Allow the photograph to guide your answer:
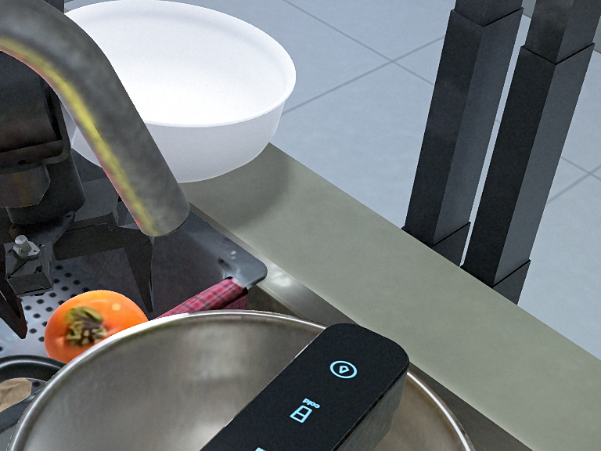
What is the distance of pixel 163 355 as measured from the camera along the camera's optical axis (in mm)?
819

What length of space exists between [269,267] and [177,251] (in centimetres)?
7.9

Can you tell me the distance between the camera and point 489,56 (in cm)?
128.6

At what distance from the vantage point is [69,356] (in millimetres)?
867

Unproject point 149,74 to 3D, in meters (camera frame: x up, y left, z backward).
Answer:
(0.139, 0.140, -1.071)

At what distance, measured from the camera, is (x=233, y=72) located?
106.1 cm

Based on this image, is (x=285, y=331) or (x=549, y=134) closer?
(x=285, y=331)

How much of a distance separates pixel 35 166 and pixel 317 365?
41.0 centimetres

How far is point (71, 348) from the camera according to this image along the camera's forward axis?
0.867 metres

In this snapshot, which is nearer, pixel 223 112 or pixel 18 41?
pixel 18 41

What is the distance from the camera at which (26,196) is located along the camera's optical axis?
809 mm

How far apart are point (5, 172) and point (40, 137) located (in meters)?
0.034

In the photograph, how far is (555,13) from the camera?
1.174 meters

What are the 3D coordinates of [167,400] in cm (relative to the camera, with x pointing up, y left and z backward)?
(-12.8, 9.7, -84.8)

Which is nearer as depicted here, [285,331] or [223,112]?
[285,331]

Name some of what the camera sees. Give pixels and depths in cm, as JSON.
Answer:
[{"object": "grey tap", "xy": [76, 71], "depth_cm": 45.7}]

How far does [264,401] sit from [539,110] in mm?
867

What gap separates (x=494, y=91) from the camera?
4.397ft
